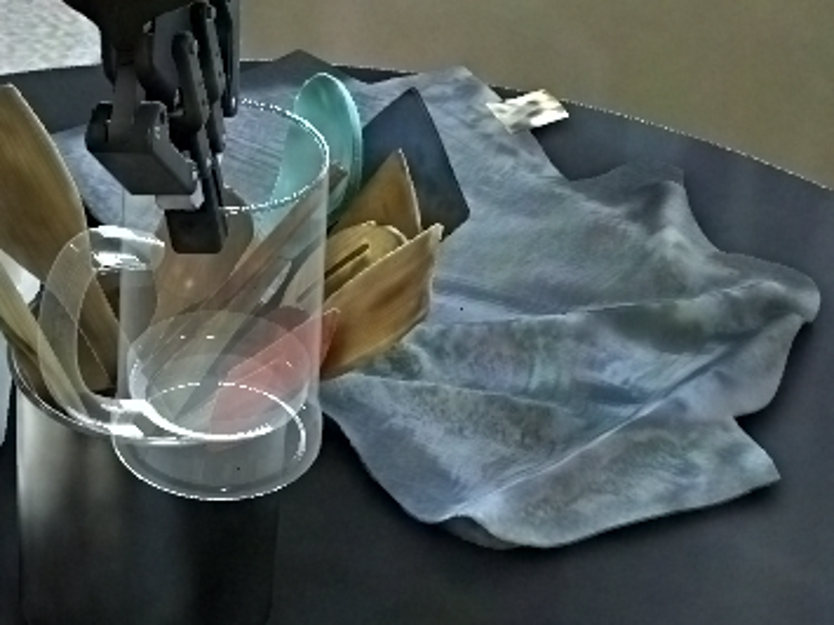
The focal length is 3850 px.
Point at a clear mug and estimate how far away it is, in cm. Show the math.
Pixel: (196, 341)
Edge pixels: (42, 294), (321, 302)
Apparent size = sqrt((321 - 42)^2 + (302 - 294)^2) = 279 px
Actual size: about 12.3 cm
Depth = focal length * actual size / apparent size = 3850 * 12.3 / 279 = 169.7 cm
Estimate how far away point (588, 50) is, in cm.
272.4
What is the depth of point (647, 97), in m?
2.705
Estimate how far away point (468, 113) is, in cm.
228.9
